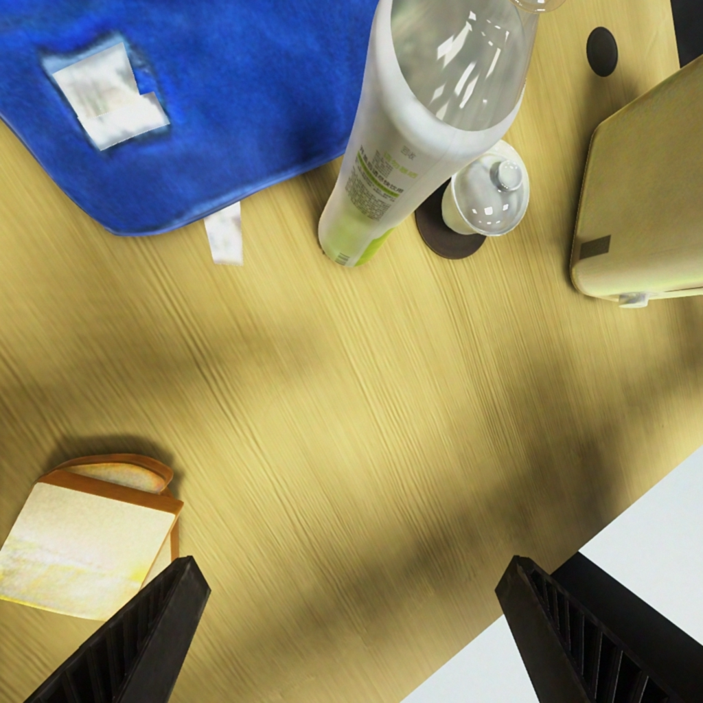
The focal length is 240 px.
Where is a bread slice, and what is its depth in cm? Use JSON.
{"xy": [123, 469], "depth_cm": 19.1}
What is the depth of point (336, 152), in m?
0.223
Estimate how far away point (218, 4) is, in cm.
17.3
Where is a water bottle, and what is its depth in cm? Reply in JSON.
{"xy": [421, 53], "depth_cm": 7.3}
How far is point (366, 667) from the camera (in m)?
0.299
